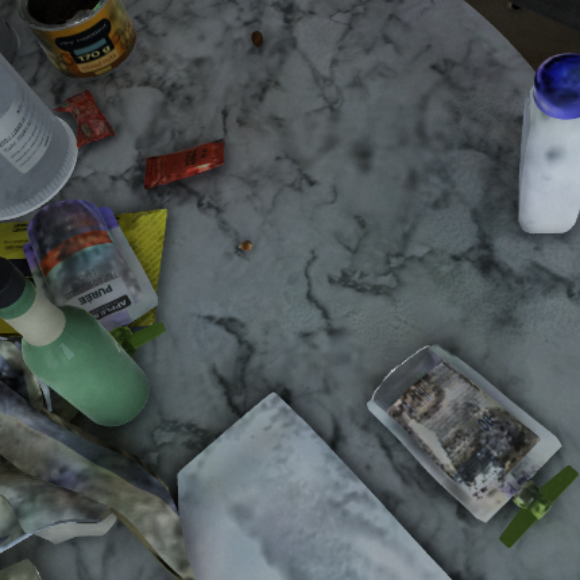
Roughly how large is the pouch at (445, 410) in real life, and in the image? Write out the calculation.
Actual span ~ 10.8 cm
Edge pixels: (399, 365), (522, 484)
Apparent span = sqrt((522 - 399)**2 + (484 - 365)**2) = 171 px
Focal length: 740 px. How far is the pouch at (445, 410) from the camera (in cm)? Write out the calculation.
Distance from the camera = focal length * actual span / apparent span = 740 * 10.8 / 171 = 46.7 cm
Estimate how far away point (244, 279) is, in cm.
56.7
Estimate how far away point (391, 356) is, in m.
0.524
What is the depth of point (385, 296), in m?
0.546
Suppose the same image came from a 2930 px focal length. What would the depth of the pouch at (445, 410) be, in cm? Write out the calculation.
Distance from the camera = focal length * actual span / apparent span = 2930 * 10.8 / 171 = 185.1 cm
